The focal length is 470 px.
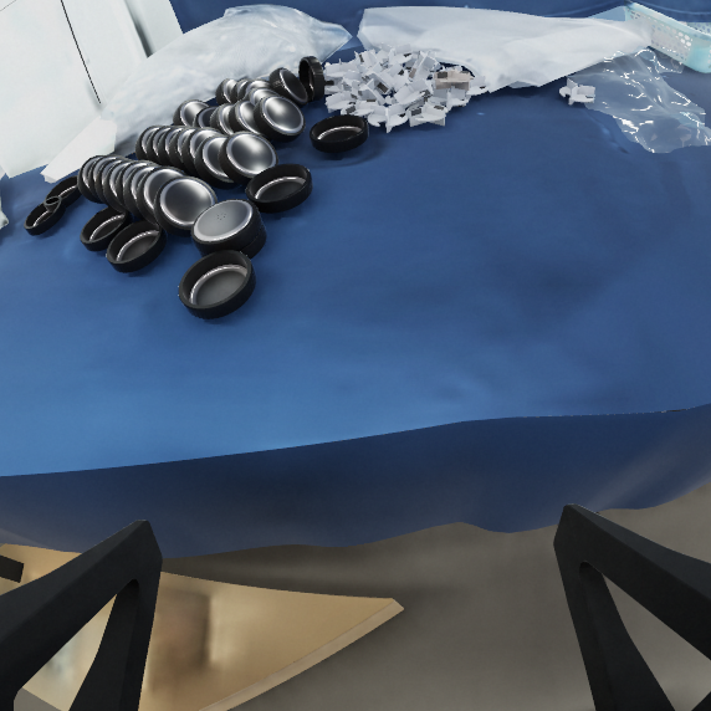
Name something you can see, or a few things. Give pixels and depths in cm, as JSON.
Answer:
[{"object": "clear plastic bag", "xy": [651, 98], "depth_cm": 41.3}, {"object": "white sheet", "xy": [522, 60], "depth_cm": 42.0}, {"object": "loose cap", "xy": [249, 152], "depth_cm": 38.5}]

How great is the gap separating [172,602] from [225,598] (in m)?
0.091

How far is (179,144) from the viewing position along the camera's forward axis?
0.396 meters

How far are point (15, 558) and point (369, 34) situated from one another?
3.456ft

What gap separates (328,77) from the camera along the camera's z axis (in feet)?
1.551

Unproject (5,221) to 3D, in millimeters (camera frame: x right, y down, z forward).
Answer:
(-443, -169, 459)

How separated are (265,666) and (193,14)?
35.51 inches

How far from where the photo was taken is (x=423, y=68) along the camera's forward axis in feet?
1.451

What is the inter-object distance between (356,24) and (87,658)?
105.6 cm

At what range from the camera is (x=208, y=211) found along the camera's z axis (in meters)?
0.350

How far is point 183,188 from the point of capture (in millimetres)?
362

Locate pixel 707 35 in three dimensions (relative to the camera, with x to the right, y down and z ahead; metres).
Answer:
(0.502, -0.457, 0.418)

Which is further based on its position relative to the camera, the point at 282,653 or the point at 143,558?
the point at 282,653

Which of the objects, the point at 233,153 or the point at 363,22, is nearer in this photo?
the point at 233,153

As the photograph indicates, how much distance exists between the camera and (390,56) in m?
0.445

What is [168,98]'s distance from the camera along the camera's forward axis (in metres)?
0.469

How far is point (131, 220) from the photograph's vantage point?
1.296 ft

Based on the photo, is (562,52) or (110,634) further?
(562,52)
